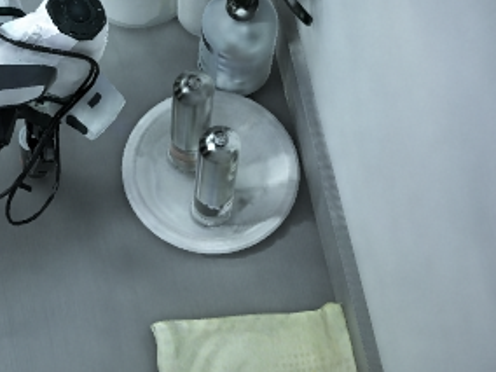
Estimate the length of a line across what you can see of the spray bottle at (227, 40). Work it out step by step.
True size: about 9.4 cm
Edge pixels: (201, 37), (274, 46)
Size in pixels = sqrt((274 - 201)^2 + (46 - 37)^2) = 74 px
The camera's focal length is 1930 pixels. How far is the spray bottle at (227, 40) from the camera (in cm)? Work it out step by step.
Distance from the camera = focal length * true size / size in pixels = 1930 * 9.4 / 74 = 245.2 cm
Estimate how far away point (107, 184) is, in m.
2.49
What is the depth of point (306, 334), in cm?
239.7
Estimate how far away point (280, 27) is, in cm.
250.0
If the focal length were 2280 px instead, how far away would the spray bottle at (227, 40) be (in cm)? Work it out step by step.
Distance from the camera = focal length * true size / size in pixels = 2280 * 9.4 / 74 = 289.6 cm
